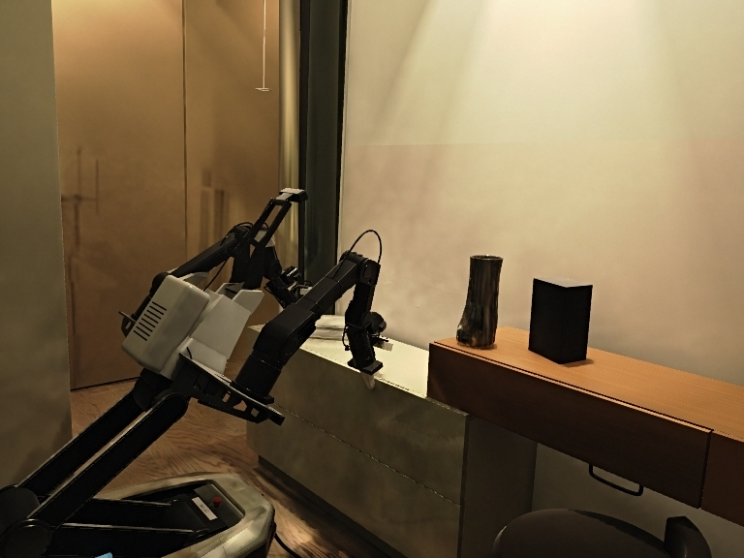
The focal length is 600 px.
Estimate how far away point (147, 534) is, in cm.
146.7
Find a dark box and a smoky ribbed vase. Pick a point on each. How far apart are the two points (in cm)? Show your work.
Dark box: at (562, 338), depth ≈ 143.4 cm
Smoky ribbed vase: at (482, 317), depth ≈ 155.1 cm
Gap across the image ≈ 17.4 cm
Depth gap = 155.1 - 143.4 = 11.7 cm
Distance = sqrt(gap across the image^2 + depth gap^2) = sqrt(17.4^2 + 11.7^2) = 21.0 cm
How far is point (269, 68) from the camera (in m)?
3.546
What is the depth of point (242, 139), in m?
3.497
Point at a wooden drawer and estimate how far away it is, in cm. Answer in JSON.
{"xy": [611, 423], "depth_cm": 121.7}
